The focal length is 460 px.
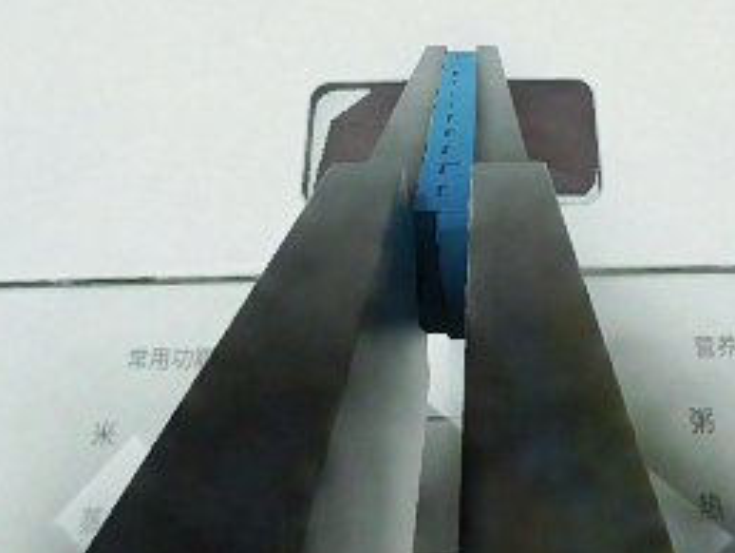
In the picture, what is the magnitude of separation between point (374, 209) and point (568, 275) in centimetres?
1.3

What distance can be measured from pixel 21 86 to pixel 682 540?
0.15 metres

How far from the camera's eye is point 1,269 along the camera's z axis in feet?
0.35

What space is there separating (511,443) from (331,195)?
0.81 inches

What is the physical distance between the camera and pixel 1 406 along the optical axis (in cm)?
10.7

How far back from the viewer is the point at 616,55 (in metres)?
0.07

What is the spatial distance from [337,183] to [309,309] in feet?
0.04

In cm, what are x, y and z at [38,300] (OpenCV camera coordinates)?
(-5.6, 0.1, 10.6)

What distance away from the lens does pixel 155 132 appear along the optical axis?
10.0cm

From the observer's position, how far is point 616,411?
18 millimetres

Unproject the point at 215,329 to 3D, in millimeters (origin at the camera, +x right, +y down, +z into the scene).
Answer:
(-24, 7, 95)

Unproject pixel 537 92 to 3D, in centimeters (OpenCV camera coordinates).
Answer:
(3.5, -3.8, 8.2)

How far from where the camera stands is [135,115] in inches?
3.99

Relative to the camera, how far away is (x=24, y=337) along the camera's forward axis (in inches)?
4.20

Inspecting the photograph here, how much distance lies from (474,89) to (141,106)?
7.2 cm

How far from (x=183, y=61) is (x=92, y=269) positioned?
0.04 m

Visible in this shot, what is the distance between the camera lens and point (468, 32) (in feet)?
0.27

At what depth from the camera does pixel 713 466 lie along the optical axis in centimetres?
7.3
